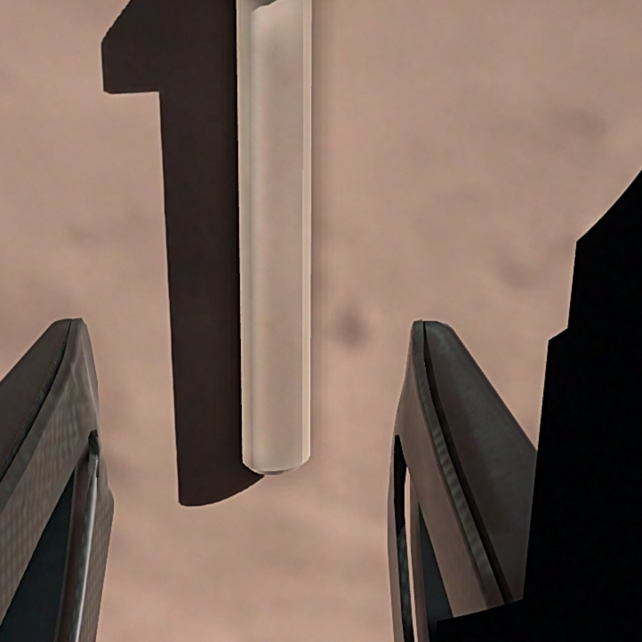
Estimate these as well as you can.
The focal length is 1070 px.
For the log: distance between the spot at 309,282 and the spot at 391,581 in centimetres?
That's roughly 5.3 centimetres.
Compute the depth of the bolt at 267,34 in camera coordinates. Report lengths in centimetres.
Its depth is about 14.0 centimetres.
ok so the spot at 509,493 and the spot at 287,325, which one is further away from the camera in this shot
Farther: the spot at 287,325
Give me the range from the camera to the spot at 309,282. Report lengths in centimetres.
15.4 centimetres, roughly.
